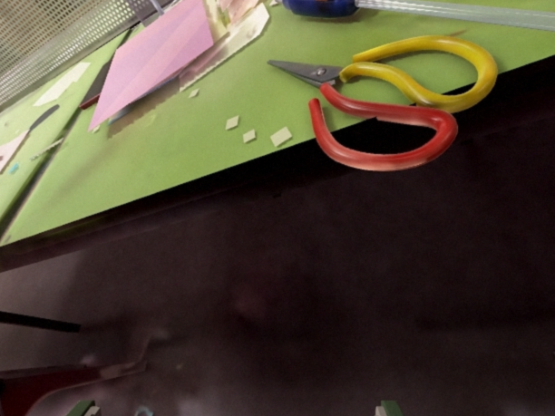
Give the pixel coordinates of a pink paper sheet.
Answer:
(158, 45)

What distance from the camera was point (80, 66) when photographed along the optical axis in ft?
2.306

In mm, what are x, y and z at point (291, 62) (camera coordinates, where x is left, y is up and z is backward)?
(-14, 137, -249)

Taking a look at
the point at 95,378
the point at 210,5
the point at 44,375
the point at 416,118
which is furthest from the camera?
the point at 95,378

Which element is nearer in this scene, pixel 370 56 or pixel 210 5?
pixel 370 56

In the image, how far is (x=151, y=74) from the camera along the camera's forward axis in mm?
373

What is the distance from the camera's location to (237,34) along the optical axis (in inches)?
13.81

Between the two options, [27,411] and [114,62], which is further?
[27,411]

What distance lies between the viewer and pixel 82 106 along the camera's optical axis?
1.621 ft

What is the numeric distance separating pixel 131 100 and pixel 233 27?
0.171 metres

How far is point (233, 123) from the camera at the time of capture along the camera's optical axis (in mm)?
253

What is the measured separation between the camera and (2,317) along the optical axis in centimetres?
123.8

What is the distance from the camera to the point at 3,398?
84.1cm

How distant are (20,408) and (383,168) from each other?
124.5 cm

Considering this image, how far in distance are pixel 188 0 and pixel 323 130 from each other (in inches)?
19.56

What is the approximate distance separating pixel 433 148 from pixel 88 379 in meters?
1.316

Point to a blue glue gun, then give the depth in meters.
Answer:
(323, 3), 0.248 meters

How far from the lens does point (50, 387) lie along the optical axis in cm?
92.9

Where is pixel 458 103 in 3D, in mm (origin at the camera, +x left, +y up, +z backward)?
(-101, 59, -148)
